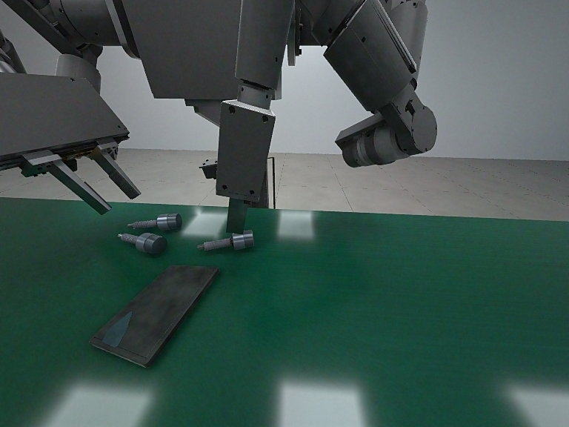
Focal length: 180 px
Let me know the depth of the grey metal cylinder at column 242, row 244. Reply in plain English.
Answer: 30.7 cm.
Let me know the depth of the dark grey rectangular slab at column 156, row 321. Reply in plain English.
Answer: 21.0 cm.
Let me know the depth of point column 393, row 222. Reply in plain English.
Answer: 40.0 cm.
